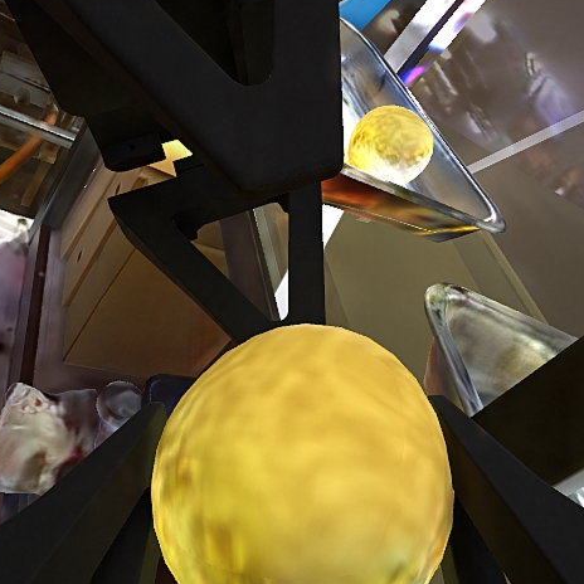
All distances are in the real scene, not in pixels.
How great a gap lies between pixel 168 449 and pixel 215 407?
0.036ft

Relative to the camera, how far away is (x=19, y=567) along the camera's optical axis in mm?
62

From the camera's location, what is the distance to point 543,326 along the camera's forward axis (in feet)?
1.005

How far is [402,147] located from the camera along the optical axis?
1.186 ft

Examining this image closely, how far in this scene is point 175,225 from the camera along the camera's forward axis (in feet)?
0.565

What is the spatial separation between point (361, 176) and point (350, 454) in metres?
0.230

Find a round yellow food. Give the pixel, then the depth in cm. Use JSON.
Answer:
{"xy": [264, 451], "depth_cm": 7.9}

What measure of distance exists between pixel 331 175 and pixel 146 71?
0.029m

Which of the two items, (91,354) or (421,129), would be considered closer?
(421,129)

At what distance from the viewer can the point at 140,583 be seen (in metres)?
0.094

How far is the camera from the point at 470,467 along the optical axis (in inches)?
3.22

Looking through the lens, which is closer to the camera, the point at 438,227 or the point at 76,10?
the point at 76,10

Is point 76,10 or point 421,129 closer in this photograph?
point 76,10

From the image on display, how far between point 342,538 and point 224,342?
0.507m

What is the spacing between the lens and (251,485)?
78 mm

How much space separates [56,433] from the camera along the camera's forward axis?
431 millimetres

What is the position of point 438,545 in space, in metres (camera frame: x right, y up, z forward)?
(0.022, -0.038, 0.086)

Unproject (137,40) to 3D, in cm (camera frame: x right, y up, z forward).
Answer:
(-2.1, 3.5, 7.8)
